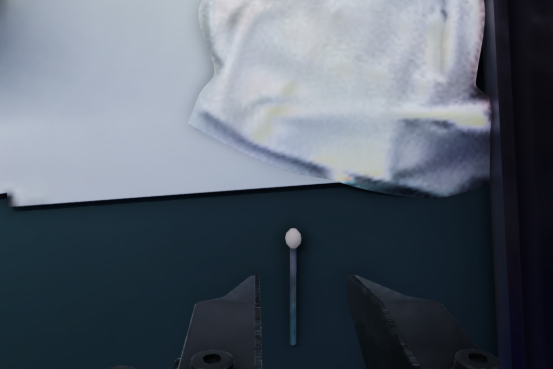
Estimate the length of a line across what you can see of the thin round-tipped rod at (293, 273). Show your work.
Actual size: about 4.2 cm
Edges: (293, 228), (293, 344)
Apparent size = 344 - 228 = 116 px
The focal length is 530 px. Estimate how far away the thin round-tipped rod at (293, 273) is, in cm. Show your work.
Depth = focal length * actual size / apparent size = 530 * 4.2 / 116 = 19.2 cm
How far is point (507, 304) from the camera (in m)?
0.17
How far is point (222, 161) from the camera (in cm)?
18.7
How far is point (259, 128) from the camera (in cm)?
17.9
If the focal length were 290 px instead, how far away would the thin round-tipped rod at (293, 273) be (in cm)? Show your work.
Depth = focal length * actual size / apparent size = 290 * 4.2 / 116 = 10.5 cm
